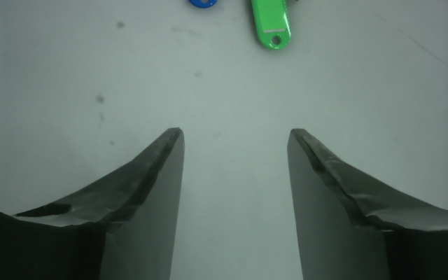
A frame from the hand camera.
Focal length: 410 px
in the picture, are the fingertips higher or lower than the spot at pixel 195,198 higher
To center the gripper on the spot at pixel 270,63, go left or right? right
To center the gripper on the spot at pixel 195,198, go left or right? left
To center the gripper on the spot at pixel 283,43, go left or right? right
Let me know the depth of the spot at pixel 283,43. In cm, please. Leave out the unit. 25.3
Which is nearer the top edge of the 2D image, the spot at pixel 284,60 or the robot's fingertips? the spot at pixel 284,60
